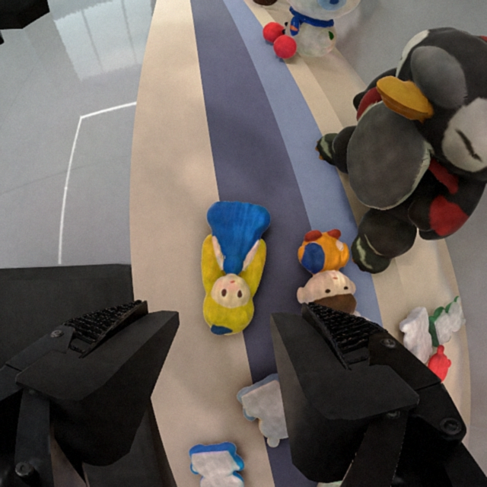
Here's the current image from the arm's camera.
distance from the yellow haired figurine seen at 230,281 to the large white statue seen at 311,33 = 0.35 metres
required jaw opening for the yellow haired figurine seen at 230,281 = 0.05 metres
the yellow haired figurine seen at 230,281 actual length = 0.10 metres
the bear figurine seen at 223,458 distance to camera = 0.13 metres
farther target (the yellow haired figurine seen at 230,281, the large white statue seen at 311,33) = the large white statue
